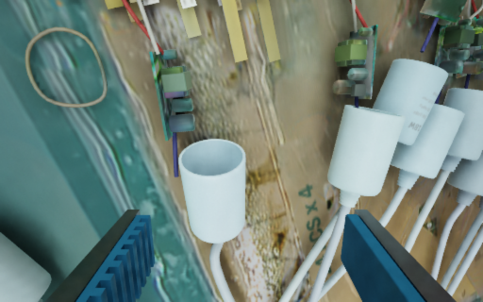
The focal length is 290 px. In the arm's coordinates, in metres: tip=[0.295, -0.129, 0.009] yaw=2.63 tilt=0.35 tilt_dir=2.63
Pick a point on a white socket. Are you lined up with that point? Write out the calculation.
White socket: pixel (207, 166)
Where the gripper would land: (218, 194)
Gap right in the image ~ 0.002 m
Gap up in the image ~ 0.002 m
Image right, in the arm's axes = (cos(yaw), sin(yaw)) = (cos(2.63), sin(2.63)) = (-0.872, 0.490)
Image up, in the arm's axes = (-sin(yaw), cos(yaw)) = (-0.490, -0.872)
Move = gap right * image right + gap up * image up = 0.002 * (-0.872, 0.490) + 0.002 * (-0.490, -0.872) = (-0.003, -0.001) m
New position = tip + move = (0.295, -0.129) + (-0.003, -0.001) = (0.292, -0.130) m
Distance to move = sqrt((-0.003)**2 + (-0.001)**2) = 0.003 m
Lined up (within 0.02 m)? 0.003 < 0.02, so yes
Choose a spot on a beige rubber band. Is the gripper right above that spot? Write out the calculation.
Beige rubber band: pixel (30, 46)
Where the gripper would land: (218, 194)
Gap right in the image ~ -0.062 m
Gap up in the image ~ 0.056 m
Image right, in the arm's axes = (cos(yaw), sin(yaw)) = (cos(2.63), sin(2.63)) = (-0.872, 0.490)
Image up, in the arm's axes = (-sin(yaw), cos(yaw)) = (-0.490, -0.872)
Move = gap right * image right + gap up * image up = -0.062 * (-0.872, 0.490) + 0.056 * (-0.490, -0.872) = (0.027, -0.079) m
New position = tip + move = (0.295, -0.129) + (0.027, -0.079) = (0.322, -0.208) m
Distance to move = sqrt(0.027**2 + (-0.079)**2) = 0.083 m
Lined up (within 0.02 m)? 0.083 >= 0.02, so no
